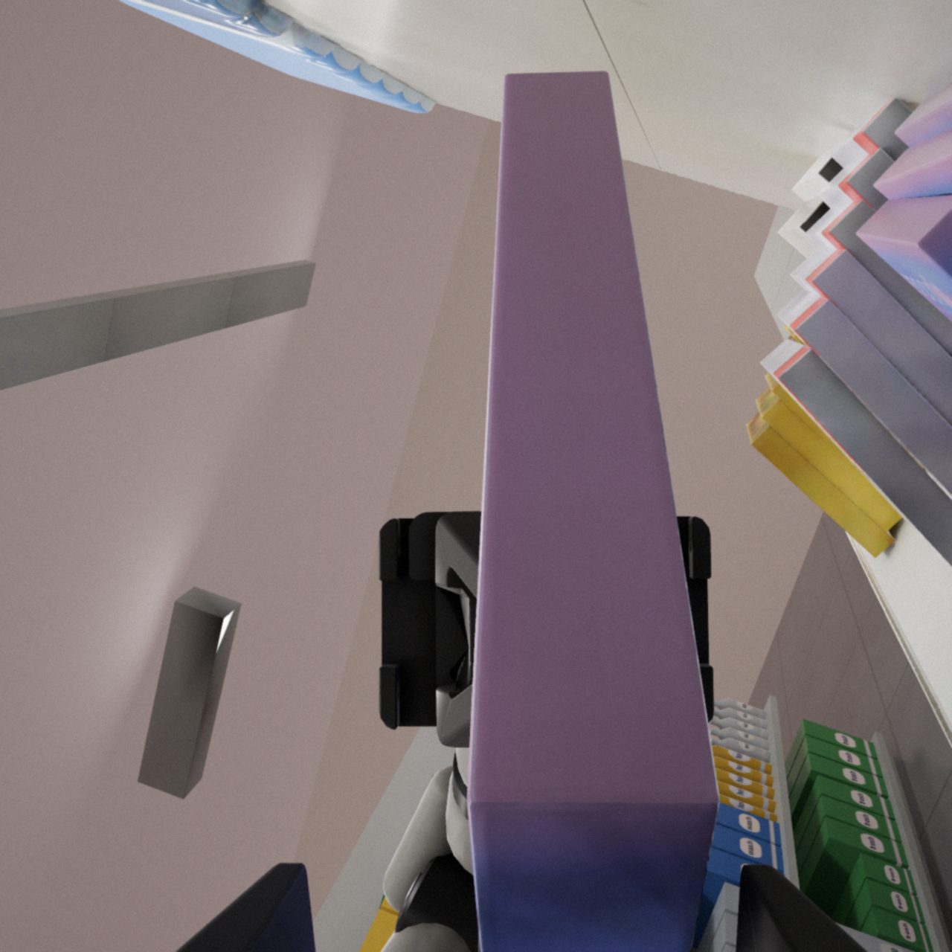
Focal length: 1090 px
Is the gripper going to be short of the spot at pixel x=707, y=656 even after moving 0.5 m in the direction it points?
no

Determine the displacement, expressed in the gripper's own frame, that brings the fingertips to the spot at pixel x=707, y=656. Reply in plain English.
In the gripper frame, the offset from the fingertips to the spot at pixel x=707, y=656 is 0.058 m right, 0.091 m down and 0.211 m forward.

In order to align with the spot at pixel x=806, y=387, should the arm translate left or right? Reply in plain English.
The spot at pixel x=806, y=387 is positioned to the gripper's right.

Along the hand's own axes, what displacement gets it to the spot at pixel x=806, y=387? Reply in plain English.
The hand-frame displacement from the fingertips to the spot at pixel x=806, y=387 is 0.125 m right, 0.054 m down and 0.383 m forward.

